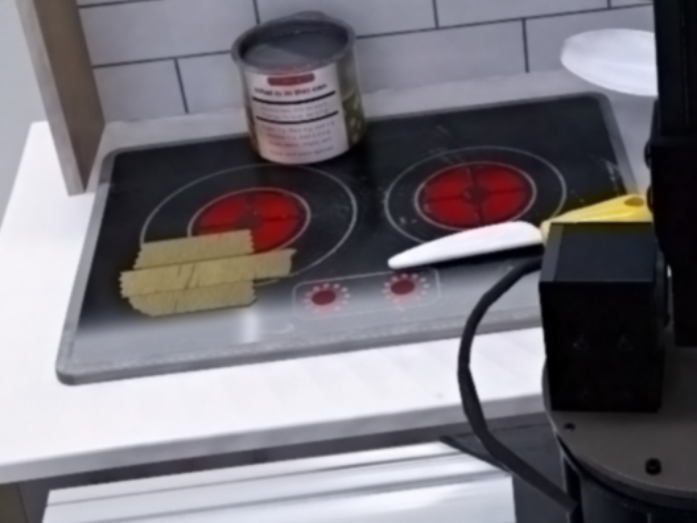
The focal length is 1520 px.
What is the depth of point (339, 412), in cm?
64.2
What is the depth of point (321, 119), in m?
0.787
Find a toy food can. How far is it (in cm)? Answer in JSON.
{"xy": [326, 120], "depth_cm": 78.9}
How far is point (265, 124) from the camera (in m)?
0.790
